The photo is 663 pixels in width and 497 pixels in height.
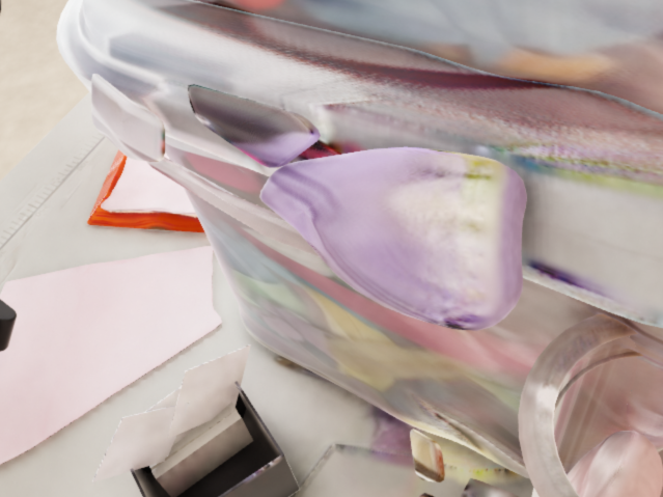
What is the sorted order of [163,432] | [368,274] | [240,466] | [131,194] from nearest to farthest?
[368,274] < [163,432] < [240,466] < [131,194]

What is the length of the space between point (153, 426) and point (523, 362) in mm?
199

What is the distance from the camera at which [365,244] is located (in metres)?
0.21

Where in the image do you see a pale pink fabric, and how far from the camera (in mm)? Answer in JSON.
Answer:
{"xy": [64, 319], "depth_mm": 546}

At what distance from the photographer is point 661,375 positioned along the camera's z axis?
0.927 ft

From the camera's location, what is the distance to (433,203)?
20.4cm

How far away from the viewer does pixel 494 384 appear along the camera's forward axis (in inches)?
14.44

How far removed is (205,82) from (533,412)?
0.16 m

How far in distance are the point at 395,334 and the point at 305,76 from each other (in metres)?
0.17

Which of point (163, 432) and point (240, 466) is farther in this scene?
point (240, 466)

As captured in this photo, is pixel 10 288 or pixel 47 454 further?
pixel 10 288

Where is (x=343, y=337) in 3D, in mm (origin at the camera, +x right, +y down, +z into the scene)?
(6, 48, 416)

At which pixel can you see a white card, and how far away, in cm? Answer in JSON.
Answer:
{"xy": [205, 384], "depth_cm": 41.9}

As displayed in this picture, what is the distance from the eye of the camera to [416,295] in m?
0.20

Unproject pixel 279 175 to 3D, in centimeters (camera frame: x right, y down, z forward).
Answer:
(-1.6, -2.3, 23.2)

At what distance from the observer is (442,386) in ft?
1.30

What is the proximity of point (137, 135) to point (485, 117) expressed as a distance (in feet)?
0.39

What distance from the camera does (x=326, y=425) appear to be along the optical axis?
47.6cm

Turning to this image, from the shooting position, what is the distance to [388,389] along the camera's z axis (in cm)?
43.7
